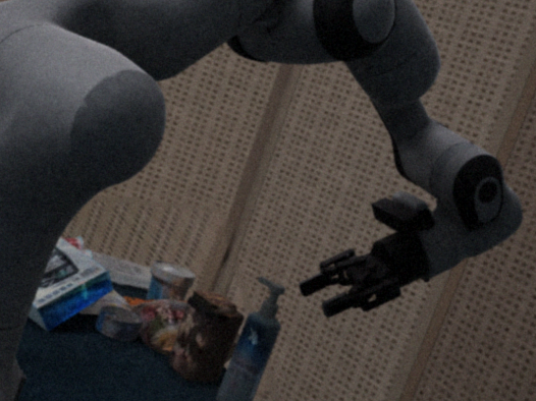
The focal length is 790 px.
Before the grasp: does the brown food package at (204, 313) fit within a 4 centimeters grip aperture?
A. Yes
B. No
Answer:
B
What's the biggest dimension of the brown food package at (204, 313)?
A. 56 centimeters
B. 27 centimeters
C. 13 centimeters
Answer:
C
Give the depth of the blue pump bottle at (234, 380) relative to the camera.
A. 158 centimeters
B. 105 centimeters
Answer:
B
